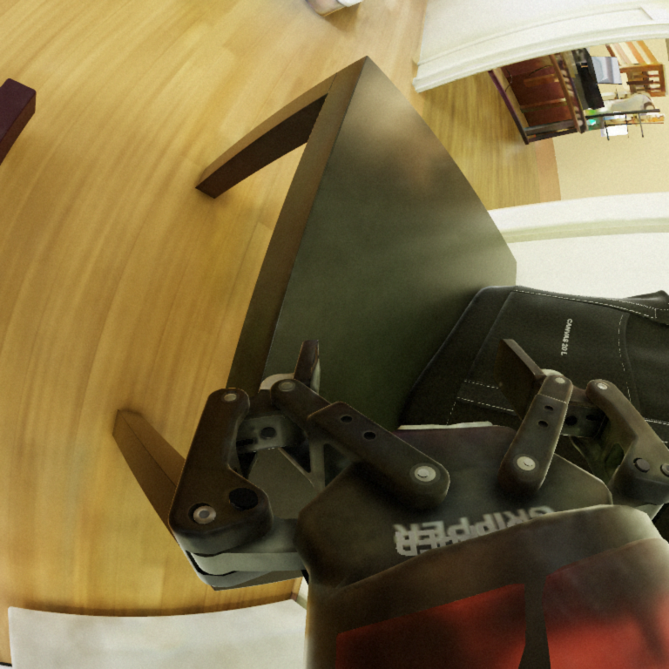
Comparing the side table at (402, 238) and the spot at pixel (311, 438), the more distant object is the side table at (402, 238).
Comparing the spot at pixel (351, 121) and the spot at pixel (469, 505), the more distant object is the spot at pixel (351, 121).
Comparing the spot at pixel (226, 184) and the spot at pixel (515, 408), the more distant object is the spot at pixel (226, 184).
